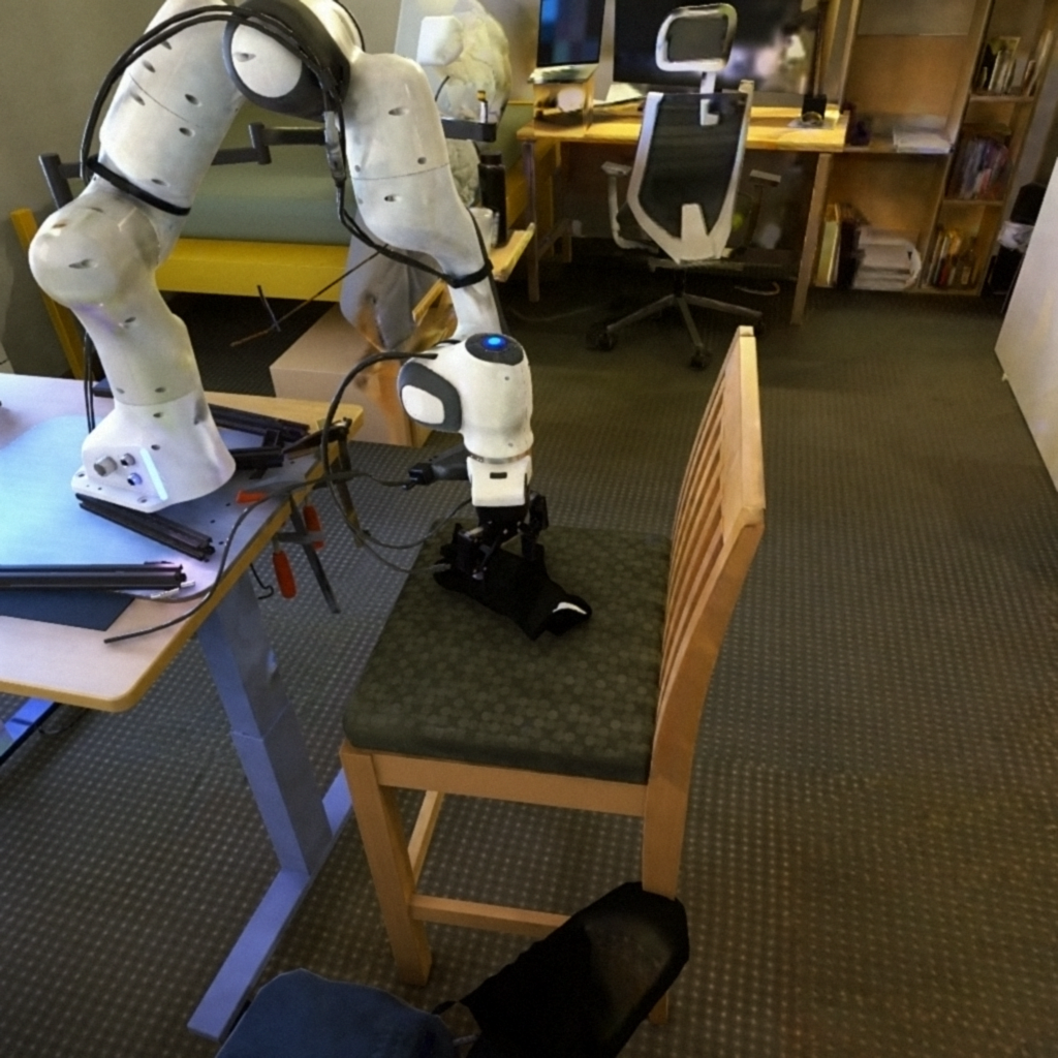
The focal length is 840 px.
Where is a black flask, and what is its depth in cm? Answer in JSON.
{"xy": [489, 169], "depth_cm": 272.0}
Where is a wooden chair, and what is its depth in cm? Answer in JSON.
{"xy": [466, 706], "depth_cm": 109.3}
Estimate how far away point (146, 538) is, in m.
1.148
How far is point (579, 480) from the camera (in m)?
2.751
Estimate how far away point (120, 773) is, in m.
1.887
